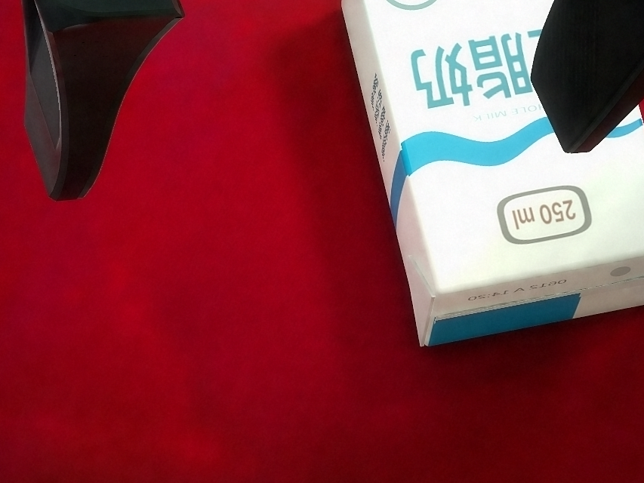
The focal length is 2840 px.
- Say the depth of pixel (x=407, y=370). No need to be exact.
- 0.76 m
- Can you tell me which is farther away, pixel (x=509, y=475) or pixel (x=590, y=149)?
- pixel (x=509, y=475)
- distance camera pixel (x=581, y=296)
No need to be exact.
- 0.75 m
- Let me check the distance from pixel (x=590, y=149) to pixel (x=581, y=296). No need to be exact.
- 0.20 m
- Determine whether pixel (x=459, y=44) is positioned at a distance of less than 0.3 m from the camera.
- no
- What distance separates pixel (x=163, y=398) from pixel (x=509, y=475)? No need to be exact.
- 0.09 m
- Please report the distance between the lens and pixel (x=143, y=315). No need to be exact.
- 0.77 m
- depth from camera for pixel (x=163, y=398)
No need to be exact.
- 0.76 m
